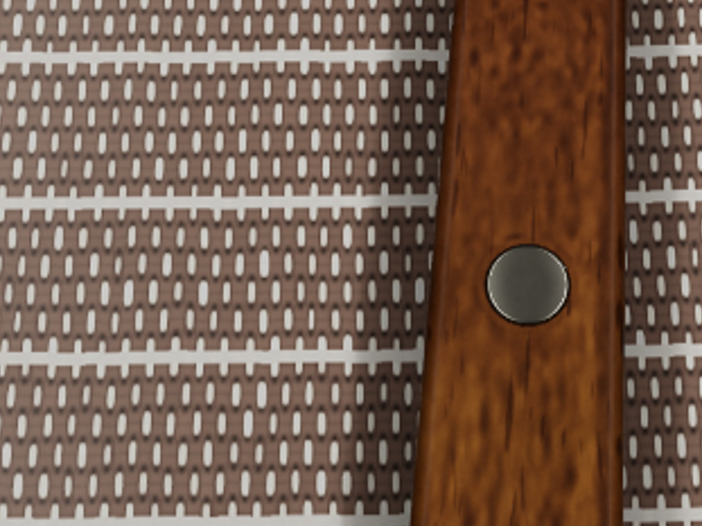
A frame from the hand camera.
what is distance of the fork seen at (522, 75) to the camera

About 129 millimeters

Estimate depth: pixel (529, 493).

About 120 millimeters

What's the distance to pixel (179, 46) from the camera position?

About 146 millimeters

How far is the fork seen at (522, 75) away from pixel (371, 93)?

About 18 millimeters

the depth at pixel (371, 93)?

About 143 millimeters

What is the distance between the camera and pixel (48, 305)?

About 139 millimeters

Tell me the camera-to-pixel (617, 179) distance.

About 126 millimeters

